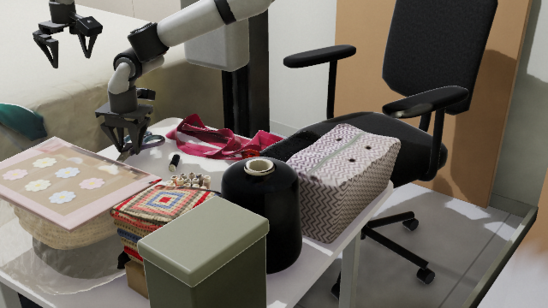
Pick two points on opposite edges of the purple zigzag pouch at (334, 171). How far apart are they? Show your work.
Real size ≈ 15.2 cm
Opposite edges: (308, 146), (368, 204)
Size in the image = √((368 − 308)² + (204 − 146)²) = 83 px
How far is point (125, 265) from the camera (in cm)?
79.9
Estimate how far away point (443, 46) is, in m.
1.771
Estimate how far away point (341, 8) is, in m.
2.416
